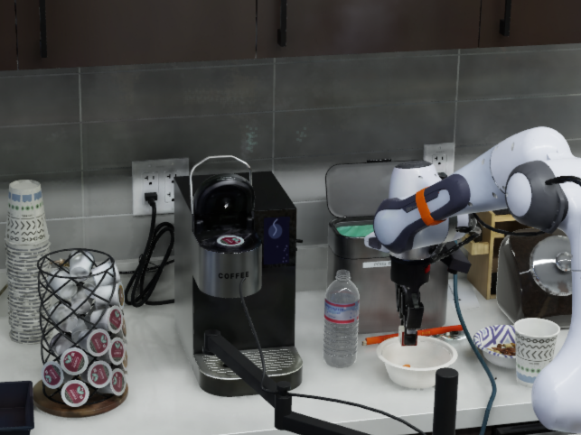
**Question:** Does the gap between the lens and the coffee pod holder @ (92,389) exceed 5 m? Return a boolean.
**Answer:** false

**Question:** From where this photo was taken, how far away is the spot at (165,148)? Reply in plain English.
**Answer:** Seen from the camera, the spot at (165,148) lies at a depth of 3.30 m.

**Question:** Find the real distance, not the image one, between the coffee pod holder @ (92,389) and the teal power cable @ (492,397). Reply in plain English.
**Answer:** The distance of the coffee pod holder @ (92,389) from the teal power cable @ (492,397) is about 0.75 m.

**Question:** What is the Euclidean distance between the spot at (237,238) and the spot at (402,176)? Reply in plain English.
**Answer:** The spot at (237,238) and the spot at (402,176) are 0.33 m apart.

